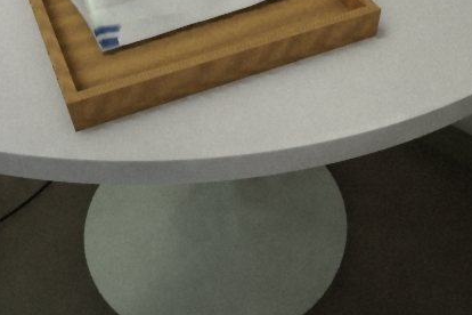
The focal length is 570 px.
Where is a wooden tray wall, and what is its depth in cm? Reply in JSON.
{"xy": [211, 67], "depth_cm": 38.0}
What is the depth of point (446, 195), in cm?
124.6
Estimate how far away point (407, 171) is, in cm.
129.1
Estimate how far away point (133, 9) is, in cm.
43.0
